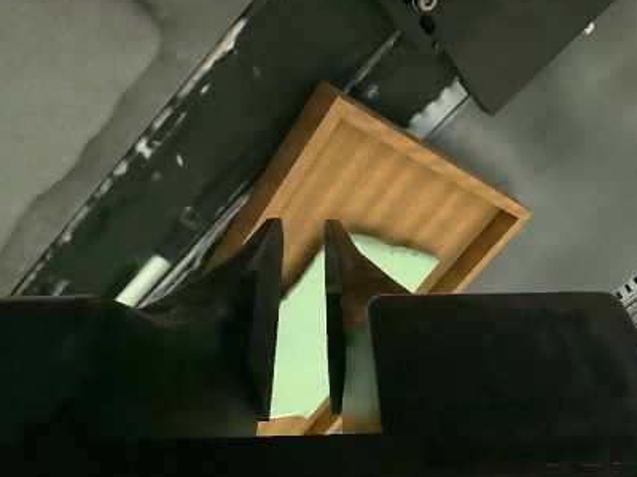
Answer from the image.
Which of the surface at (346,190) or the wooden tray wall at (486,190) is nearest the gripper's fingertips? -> the surface at (346,190)
